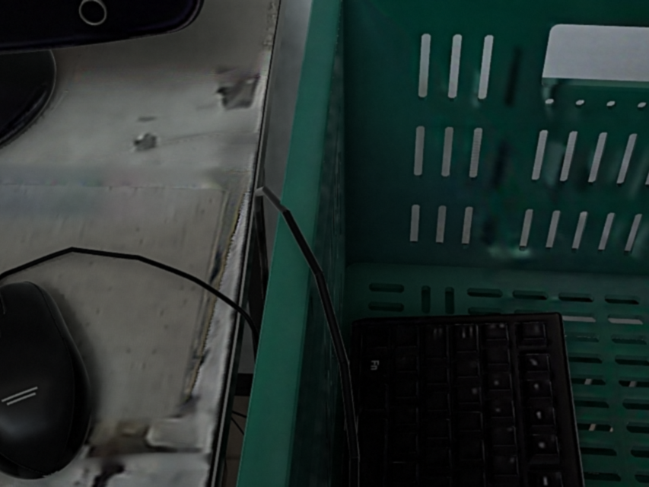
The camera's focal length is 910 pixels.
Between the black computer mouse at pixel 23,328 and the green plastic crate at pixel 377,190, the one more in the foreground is the black computer mouse.
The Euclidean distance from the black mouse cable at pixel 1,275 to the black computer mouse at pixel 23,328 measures 7.2 cm.
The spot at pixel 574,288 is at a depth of 64.9 cm.
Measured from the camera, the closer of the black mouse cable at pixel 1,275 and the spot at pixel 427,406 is the black mouse cable at pixel 1,275.
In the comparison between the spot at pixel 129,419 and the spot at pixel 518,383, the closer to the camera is the spot at pixel 129,419.
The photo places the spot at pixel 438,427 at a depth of 54.3 cm.
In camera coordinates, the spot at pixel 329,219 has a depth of 41.8 cm.
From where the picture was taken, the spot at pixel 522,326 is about 58.4 cm away.
